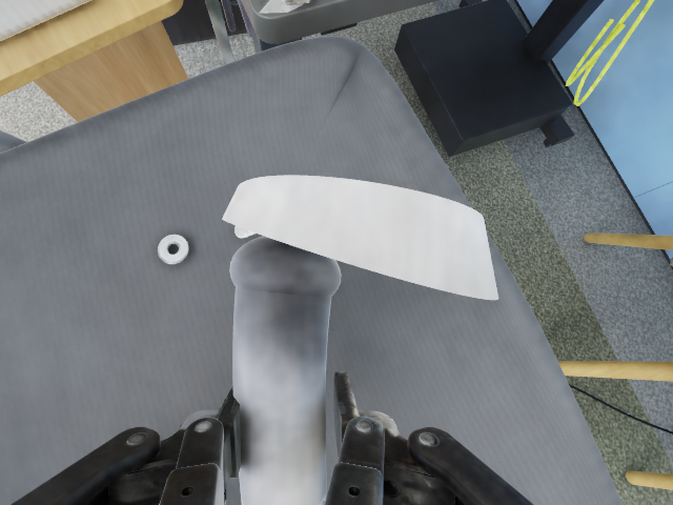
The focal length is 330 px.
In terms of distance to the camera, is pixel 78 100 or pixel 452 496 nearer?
pixel 452 496

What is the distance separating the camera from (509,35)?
40.06 inches

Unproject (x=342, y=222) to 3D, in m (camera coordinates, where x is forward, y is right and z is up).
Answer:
(0.076, 0.001, 0.007)

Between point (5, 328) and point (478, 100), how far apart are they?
1083 mm

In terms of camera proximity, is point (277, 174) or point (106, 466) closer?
point (106, 466)

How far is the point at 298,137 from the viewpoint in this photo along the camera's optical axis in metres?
0.23

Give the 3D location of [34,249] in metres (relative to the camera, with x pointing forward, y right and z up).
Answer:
(0.196, -0.192, 0.002)

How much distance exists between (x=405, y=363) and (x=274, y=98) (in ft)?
0.66

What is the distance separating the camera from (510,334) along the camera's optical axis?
0.23 metres

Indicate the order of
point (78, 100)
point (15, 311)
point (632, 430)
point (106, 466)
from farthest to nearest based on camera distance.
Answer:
point (632, 430) → point (78, 100) → point (15, 311) → point (106, 466)

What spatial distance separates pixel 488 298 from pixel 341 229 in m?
0.04

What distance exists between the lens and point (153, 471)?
0.296 feet

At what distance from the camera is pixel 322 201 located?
7.8 centimetres

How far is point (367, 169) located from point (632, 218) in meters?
1.26

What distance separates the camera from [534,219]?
3.512 ft

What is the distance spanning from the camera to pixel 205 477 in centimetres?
7.5

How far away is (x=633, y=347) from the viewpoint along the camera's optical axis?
39.45 inches
